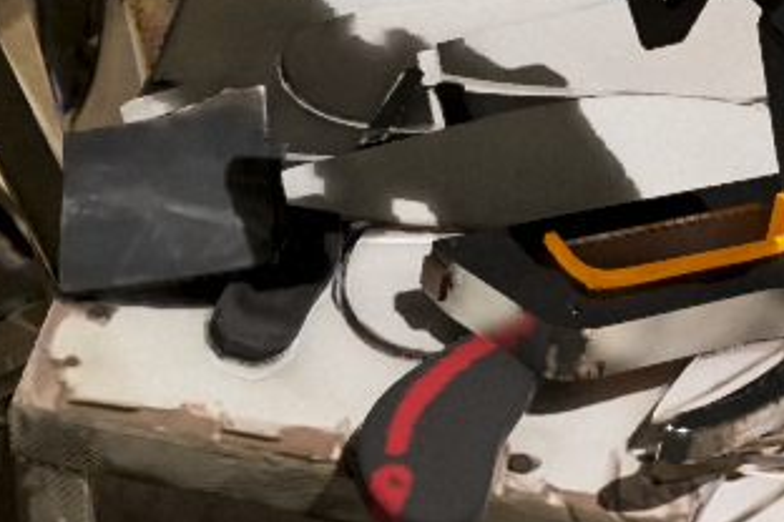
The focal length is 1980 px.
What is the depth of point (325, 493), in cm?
60.9
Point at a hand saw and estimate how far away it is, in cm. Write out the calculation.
Position in the image: (433, 480)
Edges: (372, 407), (497, 465)
Span in pixels = √((497 - 372)² + (465 - 407)²) = 138 px
Actual span ≈ 4.1 cm
Depth = focal length · actual span / span in pixels = 1980 · 4.1 / 138 = 58.8 cm
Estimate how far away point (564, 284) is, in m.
0.604
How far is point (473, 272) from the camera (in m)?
0.608
